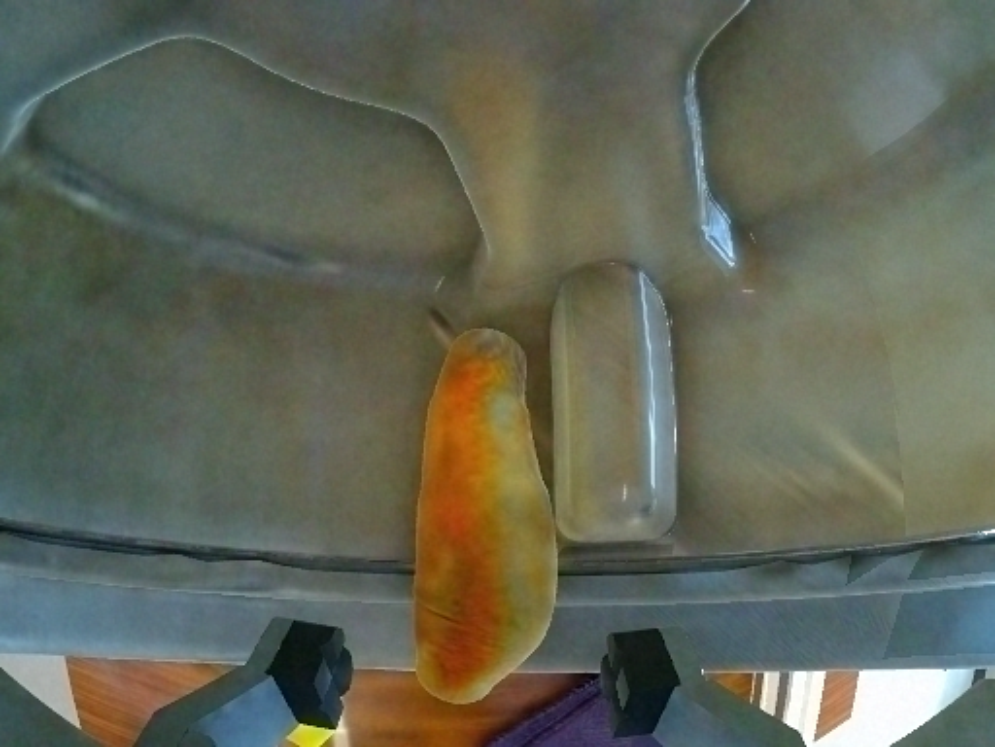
For the spot at pixel (216, 438), what's the left/right correction for the gripper in inches? Format: JSON Positive means right.
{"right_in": -2.7}
Tell me the along-axis distance from the gripper's tips to the spot at pixel (216, 438). Measure in inches. Format: JSON
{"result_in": 1.1}
From the tips of the fingers, how far forward along the approach axis is the elongated toy food at (473, 512) in inches? Format: JSON
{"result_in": 0.6}
